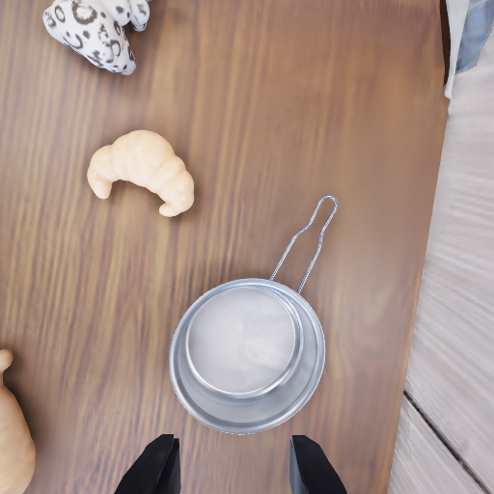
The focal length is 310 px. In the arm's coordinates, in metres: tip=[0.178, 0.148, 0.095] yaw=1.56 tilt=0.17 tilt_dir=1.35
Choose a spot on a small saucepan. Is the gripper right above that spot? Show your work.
Small saucepan: at (262, 352)
Where the gripper would land: (221, 387)
Gap right in the image ≈ 0.031 m
Gap up in the image ≈ 0.023 m
Image right, in the arm's axes = (cos(yaw), sin(yaw)) = (cos(1.56), sin(1.56)) = (0.011, 1.000)
Image up, in the arm's axes = (-sin(yaw), cos(yaw)) = (-1.000, 0.011)
Move = gap right · image right + gap up · image up = 0.031 · (0.011, 1.000) + 0.023 · (-1.000, 0.011) = (-0.023, 0.031) m
Target = tip + move = (0.178, 0.148) + (-0.023, 0.031) = (0.155, 0.179) m
Distance to move = √((-0.023)² + 0.031²) = 0.039 m
Lined up (within 0.02 m)? 0.039 ≥ 0.02, so no
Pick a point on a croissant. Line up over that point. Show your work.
Croissant: at (145, 150)
Where the gripper would land: (221, 387)
Gap right in the image ≈ -0.046 m
Gap up in the image ≈ 0.159 m
Image right, in the arm's axes = (cos(yaw), sin(yaw)) = (cos(1.56), sin(1.56)) = (0.011, 1.000)
Image up, in the arm's axes = (-sin(yaw), cos(yaw)) = (-1.000, 0.011)
Move = gap right · image right + gap up · image up = -0.046 · (0.011, 1.000) + 0.159 · (-1.000, 0.011) = (-0.160, -0.044) m
Target = tip + move = (0.178, 0.148) + (-0.160, -0.044) = (0.018, 0.104) m
Distance to move = √((-0.160)² + (-0.044)²) = 0.166 m
Lined up to begin with (within 0.02 m)? 0.166 ≥ 0.02, so no
